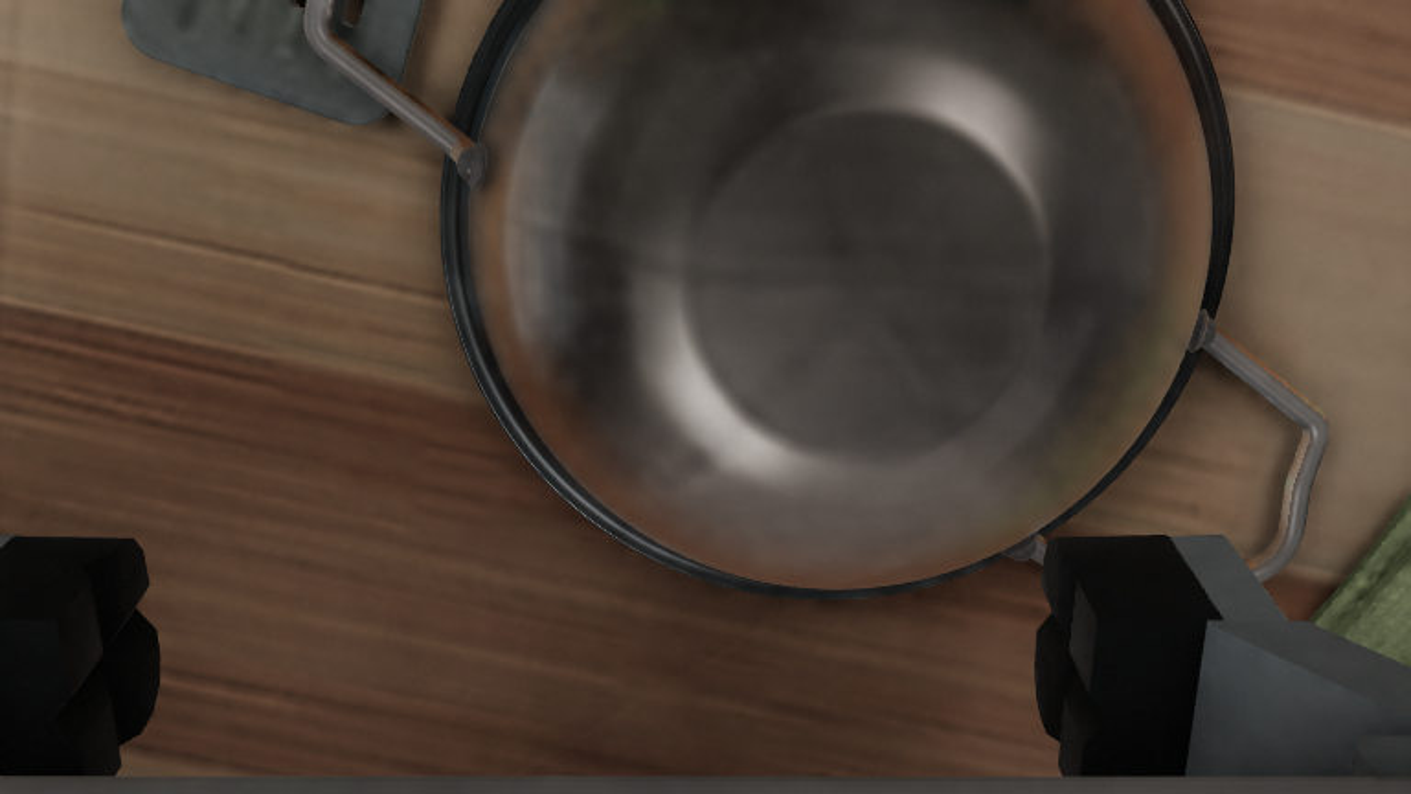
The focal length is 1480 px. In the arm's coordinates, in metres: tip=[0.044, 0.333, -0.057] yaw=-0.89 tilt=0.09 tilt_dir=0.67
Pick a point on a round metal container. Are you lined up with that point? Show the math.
Round metal container: at (733, 260)
Spot straight below the gripper: (620, 463)
Error right in the image ≈ 0.012 m
Error up in the image ≈ 0.025 m
Image right, in the arm's axes = (cos(yaw), sin(yaw)) = (cos(-0.89), sin(-0.89)) = (0.629, -0.777)
Image up, in the arm's axes = (-sin(yaw), cos(yaw)) = (0.777, 0.629)
Move = error right * image right + error up * image up = 0.012 * (0.629, -0.777) + 0.025 * (0.777, 0.629) = (0.027, 0.006) m
New position = tip + move = (0.044, 0.333) + (0.027, 0.006) = (0.071, 0.339) m
Distance to move = sqrt(0.027^2 + 0.006^2) = 0.028 m
Lined up (within 0.02 m)? 0.028 >= 0.02, so no
